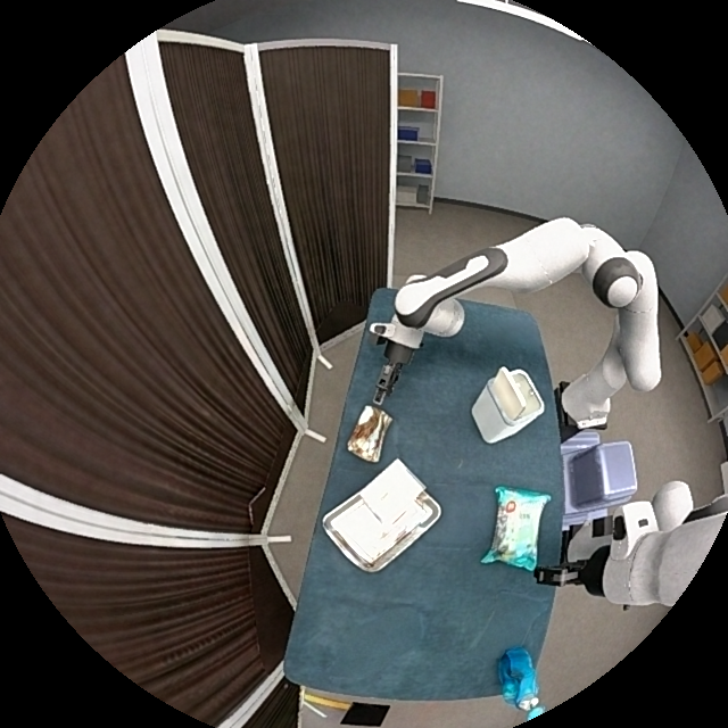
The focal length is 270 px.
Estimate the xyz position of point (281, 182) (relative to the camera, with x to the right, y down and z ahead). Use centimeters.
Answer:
(-32.4, -71.4, 86.6)

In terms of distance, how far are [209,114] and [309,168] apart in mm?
558

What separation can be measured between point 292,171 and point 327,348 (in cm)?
116.4

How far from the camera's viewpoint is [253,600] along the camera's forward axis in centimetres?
67.5

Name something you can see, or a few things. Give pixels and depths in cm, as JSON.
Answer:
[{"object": "snack bag", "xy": [369, 448], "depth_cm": 70.0}, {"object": "white cardboard box", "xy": [379, 491], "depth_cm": 48.9}, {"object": "white bin", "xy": [501, 396], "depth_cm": 62.1}]

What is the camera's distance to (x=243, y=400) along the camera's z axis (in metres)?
0.864

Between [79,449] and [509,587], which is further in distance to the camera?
[509,587]

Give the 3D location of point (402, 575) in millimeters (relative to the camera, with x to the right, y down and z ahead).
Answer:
(95, 526, 528)

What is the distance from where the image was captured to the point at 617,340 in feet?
1.700

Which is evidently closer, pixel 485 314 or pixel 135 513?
pixel 135 513

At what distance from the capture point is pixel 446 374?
0.852 meters

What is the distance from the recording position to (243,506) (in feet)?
3.069

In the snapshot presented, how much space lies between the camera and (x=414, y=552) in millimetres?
562

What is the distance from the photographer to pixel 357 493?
0.637 m

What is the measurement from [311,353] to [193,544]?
1.255 m

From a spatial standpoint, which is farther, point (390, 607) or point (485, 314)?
point (485, 314)

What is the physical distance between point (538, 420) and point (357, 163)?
4.115 ft

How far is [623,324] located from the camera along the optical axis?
0.424 metres
